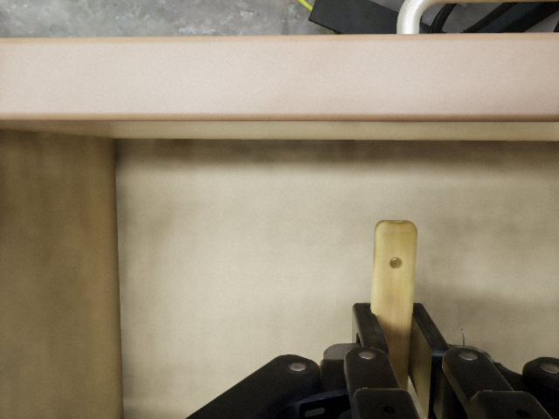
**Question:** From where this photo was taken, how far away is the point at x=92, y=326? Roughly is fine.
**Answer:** Approx. 21 centimetres

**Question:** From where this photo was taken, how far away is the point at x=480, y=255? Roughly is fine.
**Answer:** Approx. 22 centimetres

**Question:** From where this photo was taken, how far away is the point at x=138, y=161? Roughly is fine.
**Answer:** Approx. 23 centimetres

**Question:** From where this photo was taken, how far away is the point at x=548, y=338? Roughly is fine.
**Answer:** Approx. 22 centimetres

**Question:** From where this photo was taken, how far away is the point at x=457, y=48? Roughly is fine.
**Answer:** Approx. 9 centimetres

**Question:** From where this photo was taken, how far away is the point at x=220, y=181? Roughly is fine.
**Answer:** Approx. 23 centimetres

